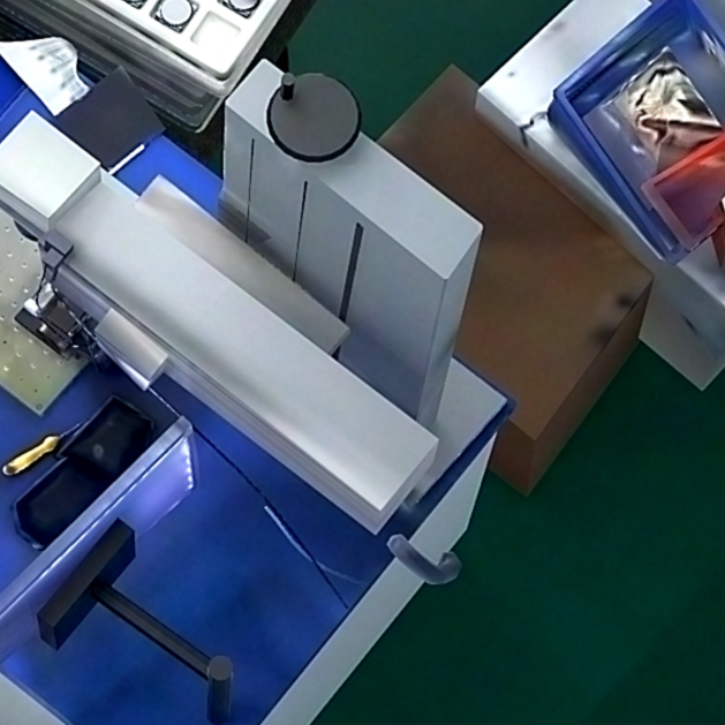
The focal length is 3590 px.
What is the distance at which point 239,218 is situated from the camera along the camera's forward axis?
176.41 inches

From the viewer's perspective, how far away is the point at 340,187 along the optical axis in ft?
13.538

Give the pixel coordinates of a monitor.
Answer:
(85, 551)

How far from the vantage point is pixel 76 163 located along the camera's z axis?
440.4 centimetres

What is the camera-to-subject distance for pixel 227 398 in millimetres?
4380

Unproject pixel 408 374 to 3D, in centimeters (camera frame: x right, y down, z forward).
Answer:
(5.8, 1.4, 451.0)

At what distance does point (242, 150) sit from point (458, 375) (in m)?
0.750

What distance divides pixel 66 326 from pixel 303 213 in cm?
68.6

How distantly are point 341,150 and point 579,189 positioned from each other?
130.2 cm

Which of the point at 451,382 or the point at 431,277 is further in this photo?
the point at 451,382

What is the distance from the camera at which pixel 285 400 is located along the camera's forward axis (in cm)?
435.4

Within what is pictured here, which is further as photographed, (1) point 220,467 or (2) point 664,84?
(2) point 664,84

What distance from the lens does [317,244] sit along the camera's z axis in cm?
434.1

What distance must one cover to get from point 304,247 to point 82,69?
0.973 meters

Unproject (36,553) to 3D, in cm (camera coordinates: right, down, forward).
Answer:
(-43.6, 25.6, 480.3)

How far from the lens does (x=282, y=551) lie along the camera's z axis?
4.821 m

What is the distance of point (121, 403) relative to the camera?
15.907 feet

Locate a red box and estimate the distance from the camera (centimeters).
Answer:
[722,178], 531.1 centimeters
